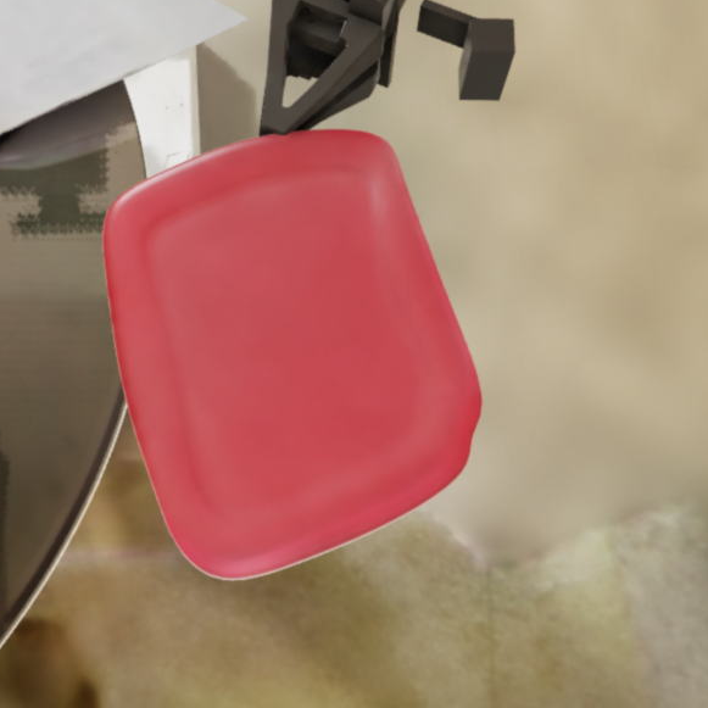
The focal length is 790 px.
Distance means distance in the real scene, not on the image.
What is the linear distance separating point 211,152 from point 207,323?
0.101m

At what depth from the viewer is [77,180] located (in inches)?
25.27

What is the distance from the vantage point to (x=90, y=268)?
2.031ft

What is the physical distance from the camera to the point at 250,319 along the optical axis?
1.328 ft

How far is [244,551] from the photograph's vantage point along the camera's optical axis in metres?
0.362

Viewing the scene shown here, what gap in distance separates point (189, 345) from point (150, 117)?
1.007 metres

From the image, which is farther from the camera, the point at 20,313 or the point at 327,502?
the point at 20,313

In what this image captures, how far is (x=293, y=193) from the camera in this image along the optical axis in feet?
1.419

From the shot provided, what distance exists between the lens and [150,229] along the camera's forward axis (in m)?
0.421

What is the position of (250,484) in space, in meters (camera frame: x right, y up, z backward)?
(-0.050, -0.063, -0.375)

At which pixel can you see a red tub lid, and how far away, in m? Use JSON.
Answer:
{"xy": [344, 364], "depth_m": 0.398}

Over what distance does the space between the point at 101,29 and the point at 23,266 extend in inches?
8.27

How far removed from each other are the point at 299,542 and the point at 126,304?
152 millimetres

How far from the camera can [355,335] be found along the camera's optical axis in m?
0.404

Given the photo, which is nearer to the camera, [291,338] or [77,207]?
[291,338]

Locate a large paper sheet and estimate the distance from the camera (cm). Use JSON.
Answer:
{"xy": [61, 43], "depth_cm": 65.3}

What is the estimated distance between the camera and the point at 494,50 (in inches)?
17.61

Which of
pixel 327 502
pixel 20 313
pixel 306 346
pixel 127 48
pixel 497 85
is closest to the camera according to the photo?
pixel 327 502

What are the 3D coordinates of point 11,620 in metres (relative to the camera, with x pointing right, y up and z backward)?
(-0.237, -0.185, -0.530)
